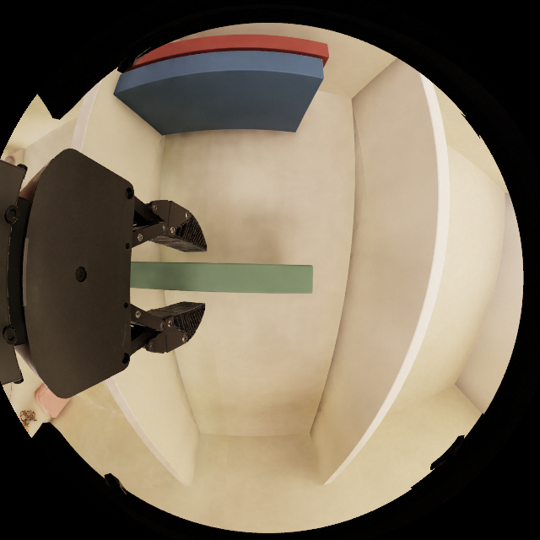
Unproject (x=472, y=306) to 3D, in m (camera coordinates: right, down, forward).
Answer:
(0.711, 0.129, 0.439)

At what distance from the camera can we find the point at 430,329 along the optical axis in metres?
0.431

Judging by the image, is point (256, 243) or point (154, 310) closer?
point (154, 310)

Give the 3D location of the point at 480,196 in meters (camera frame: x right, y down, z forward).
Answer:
(0.650, -0.228, 0.343)

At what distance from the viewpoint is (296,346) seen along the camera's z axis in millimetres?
396

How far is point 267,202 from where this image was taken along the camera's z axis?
32.2cm

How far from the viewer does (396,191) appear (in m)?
0.210

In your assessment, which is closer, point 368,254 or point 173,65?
point 173,65

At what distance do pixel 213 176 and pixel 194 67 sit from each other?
0.632 ft

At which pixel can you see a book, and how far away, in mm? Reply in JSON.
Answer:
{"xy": [213, 281], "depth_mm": 171}

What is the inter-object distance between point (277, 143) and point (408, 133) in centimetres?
21.2

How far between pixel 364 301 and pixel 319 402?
347 mm

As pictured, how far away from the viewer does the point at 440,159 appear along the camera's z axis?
5.19 inches

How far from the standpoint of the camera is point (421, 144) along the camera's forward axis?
5.85 inches

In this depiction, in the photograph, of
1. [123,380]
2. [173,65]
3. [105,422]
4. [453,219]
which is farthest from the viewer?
[105,422]

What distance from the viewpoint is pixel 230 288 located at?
6.79 inches

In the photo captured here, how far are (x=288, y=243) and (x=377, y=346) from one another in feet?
0.725

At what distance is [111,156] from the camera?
15.4cm
